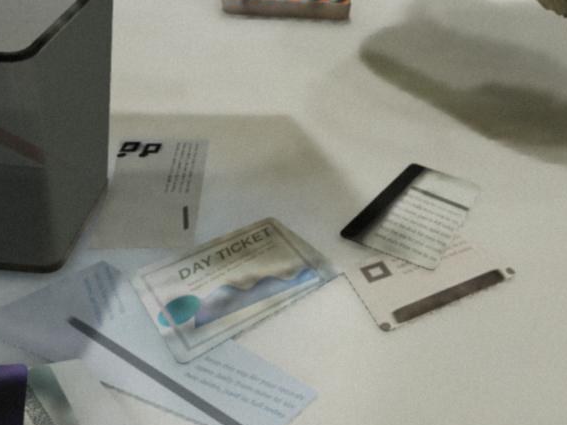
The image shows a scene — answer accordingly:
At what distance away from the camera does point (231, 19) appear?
0.526m

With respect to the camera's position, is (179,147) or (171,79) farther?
(171,79)

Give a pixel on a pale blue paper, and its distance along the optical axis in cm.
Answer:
[264,396], 24.4 cm

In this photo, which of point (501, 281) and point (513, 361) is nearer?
point (513, 361)

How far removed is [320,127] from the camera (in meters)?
0.404

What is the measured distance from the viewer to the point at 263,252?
30.8cm

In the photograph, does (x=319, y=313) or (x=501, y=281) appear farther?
(x=501, y=281)

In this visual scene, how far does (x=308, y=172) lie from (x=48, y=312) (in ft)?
0.519

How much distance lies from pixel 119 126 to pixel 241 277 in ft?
0.482

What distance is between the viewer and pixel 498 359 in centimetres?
26.6

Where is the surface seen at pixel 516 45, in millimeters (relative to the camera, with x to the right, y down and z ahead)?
(192, -138, 529)

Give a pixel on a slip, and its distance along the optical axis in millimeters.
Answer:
(155, 209), 328 millimeters

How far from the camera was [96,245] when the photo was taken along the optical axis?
30.5 cm

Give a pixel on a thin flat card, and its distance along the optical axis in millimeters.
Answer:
(389, 226), 328 millimeters

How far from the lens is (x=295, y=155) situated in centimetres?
37.8

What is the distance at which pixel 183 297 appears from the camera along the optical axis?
0.921 feet

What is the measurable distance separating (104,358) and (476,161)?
0.244m

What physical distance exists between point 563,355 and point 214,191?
0.188m

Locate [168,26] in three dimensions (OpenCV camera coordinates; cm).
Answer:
(-8.7, -14.2, 50.6)

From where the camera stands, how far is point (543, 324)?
28.3 cm
